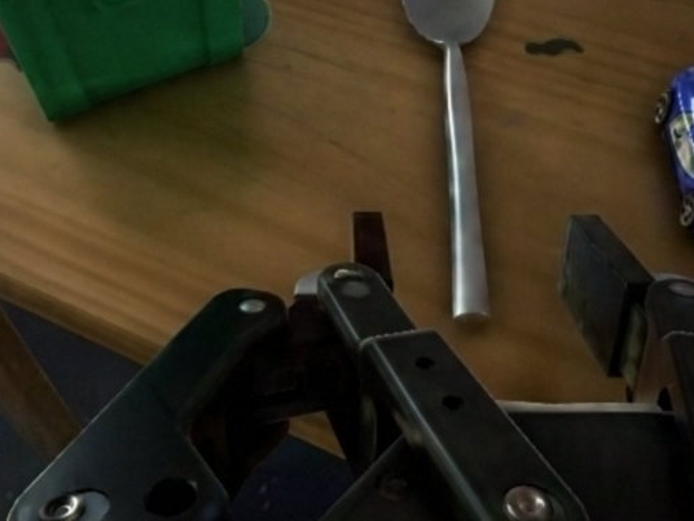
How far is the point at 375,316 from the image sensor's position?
4.49 inches

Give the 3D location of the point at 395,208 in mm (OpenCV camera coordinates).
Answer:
(14, -16, 208)

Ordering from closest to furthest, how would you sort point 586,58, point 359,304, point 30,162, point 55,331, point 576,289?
point 359,304 → point 576,289 → point 30,162 → point 586,58 → point 55,331

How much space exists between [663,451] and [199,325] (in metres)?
0.069

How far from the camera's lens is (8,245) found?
19.8cm

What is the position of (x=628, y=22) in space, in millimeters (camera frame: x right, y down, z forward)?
(106, -89, 262)

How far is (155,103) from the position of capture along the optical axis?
233 millimetres

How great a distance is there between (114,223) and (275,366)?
0.106 m

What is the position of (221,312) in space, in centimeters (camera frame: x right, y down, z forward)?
(-2.1, 0.9, 11.5)

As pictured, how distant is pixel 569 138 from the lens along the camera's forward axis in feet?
0.742

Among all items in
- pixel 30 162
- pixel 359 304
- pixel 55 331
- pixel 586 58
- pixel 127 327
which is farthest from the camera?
pixel 55 331

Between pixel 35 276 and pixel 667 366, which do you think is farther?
pixel 35 276

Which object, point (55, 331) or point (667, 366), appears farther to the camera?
point (55, 331)

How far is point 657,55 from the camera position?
9.88 inches

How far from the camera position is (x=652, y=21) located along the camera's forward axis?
26.3 centimetres

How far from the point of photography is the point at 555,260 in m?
0.198

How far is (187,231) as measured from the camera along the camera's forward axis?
20.2 centimetres

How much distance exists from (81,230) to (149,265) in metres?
0.025

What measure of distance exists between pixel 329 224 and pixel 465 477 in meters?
0.132

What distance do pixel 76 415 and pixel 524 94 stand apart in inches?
25.24

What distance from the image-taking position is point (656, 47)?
254mm

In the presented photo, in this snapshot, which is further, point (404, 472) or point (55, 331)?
point (55, 331)

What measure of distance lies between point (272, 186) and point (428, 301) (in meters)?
0.061
